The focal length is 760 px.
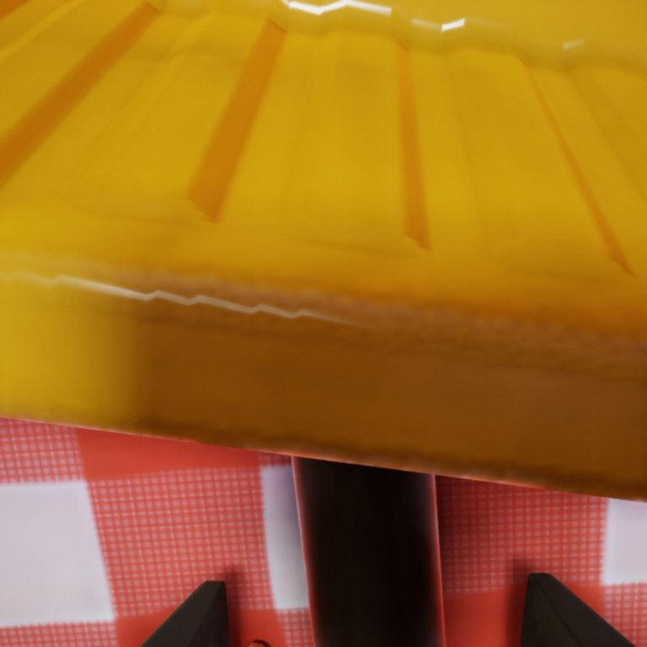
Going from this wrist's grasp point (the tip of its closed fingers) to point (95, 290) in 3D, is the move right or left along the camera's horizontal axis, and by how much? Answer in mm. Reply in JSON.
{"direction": "left", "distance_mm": 21}

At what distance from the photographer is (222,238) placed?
5.1 cm

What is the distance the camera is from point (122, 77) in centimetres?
7.3

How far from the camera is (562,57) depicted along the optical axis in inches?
3.72

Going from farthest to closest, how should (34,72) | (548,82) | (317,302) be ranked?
(548,82) > (34,72) > (317,302)

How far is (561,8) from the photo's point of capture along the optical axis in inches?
3.68

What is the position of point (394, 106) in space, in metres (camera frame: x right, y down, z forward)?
(0.007, -0.021, 0.073)

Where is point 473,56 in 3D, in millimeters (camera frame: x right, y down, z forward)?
(18, -32, 90)

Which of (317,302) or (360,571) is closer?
(317,302)

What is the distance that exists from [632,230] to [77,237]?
42 mm

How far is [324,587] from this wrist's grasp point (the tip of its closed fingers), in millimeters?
12

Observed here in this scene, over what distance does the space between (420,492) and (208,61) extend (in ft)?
0.189

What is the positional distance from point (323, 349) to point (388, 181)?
0.058 ft

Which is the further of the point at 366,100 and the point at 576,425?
the point at 366,100

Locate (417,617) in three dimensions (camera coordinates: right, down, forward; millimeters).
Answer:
(12, 39, 101)

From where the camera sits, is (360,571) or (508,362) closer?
(508,362)

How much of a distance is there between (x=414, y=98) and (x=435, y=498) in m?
0.053

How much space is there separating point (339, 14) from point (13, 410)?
2.58 inches

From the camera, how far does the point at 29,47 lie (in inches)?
2.91

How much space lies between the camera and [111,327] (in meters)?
0.048

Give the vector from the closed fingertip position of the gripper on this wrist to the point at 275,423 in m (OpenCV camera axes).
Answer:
(-0.010, -0.034, -0.059)

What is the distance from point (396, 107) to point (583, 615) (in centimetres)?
6.1

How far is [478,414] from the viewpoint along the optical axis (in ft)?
0.161

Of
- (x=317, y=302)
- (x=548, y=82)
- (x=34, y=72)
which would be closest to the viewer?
(x=317, y=302)

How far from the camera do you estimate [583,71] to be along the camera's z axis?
0.300 ft

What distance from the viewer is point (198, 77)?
7.3 cm
